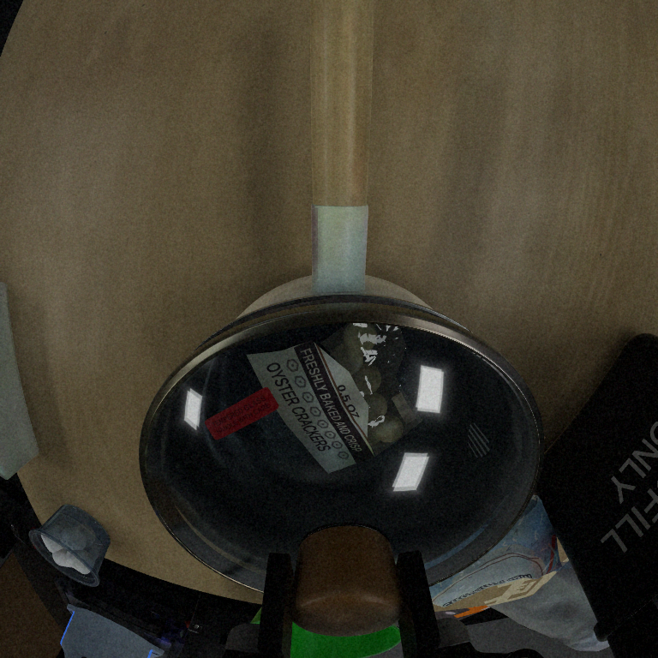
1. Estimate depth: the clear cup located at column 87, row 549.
0.231 meters
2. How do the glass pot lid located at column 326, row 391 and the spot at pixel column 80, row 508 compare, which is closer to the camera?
The glass pot lid located at column 326, row 391
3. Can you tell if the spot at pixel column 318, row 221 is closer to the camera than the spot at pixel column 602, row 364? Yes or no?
Yes
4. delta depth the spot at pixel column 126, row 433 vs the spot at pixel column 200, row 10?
0.093 meters
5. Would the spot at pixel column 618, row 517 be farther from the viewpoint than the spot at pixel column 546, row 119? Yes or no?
No
